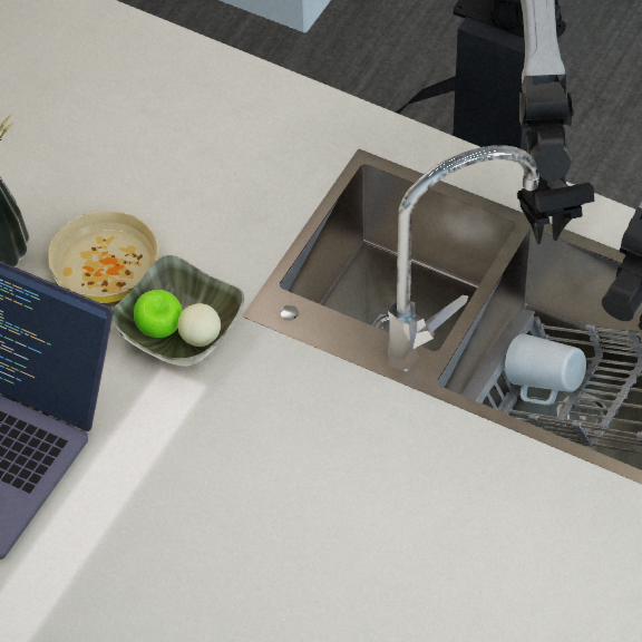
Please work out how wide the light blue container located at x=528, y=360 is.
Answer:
0.13 m.
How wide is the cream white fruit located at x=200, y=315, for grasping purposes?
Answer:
0.07 m.
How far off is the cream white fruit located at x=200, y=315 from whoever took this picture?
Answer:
3.38 m.
